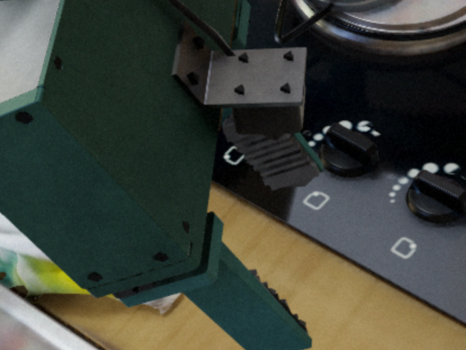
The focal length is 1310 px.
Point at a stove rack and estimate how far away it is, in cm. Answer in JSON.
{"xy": [323, 15], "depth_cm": 80.9}
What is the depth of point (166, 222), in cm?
41.8
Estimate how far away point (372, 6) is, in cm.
80.9
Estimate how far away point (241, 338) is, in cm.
50.2
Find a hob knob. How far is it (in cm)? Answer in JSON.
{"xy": [435, 191], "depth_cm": 71.2}
